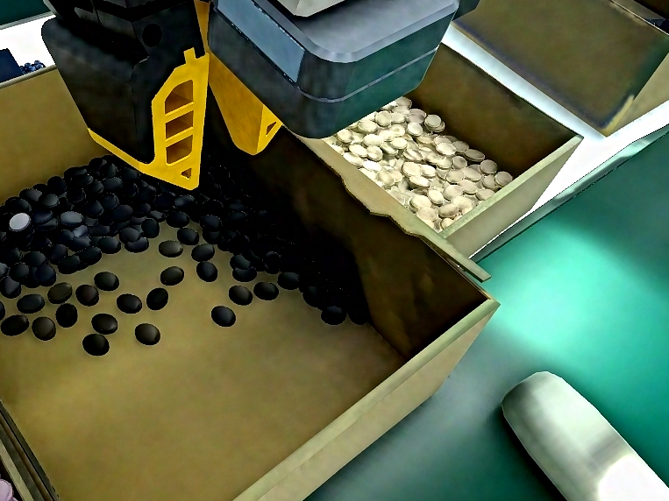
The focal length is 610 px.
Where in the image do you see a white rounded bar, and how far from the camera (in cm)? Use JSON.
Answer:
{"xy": [582, 448], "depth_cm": 27.0}

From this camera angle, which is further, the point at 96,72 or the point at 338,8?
the point at 96,72

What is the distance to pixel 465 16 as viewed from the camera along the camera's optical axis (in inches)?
19.48

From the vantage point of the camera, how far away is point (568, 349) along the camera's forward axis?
0.336 metres

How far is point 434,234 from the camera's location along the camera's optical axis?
0.259 metres

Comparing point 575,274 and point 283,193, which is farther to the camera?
point 575,274

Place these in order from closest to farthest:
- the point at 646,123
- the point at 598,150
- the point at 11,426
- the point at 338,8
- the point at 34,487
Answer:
the point at 338,8
the point at 11,426
the point at 34,487
the point at 598,150
the point at 646,123

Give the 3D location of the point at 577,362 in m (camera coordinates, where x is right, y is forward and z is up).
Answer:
(0.123, 0.332, -0.058)

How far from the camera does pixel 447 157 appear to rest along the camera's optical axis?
38.2 centimetres

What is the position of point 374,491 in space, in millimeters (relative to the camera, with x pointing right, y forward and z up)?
(17, 264, -105)

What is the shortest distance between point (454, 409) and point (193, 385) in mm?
125

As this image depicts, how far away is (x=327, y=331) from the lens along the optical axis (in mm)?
301

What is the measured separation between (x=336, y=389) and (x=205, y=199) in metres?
0.128

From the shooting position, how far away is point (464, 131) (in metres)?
0.397

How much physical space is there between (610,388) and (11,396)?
288 mm

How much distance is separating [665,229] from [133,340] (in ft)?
1.088

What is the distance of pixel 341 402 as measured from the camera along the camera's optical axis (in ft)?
0.916

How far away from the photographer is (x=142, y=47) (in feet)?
0.521
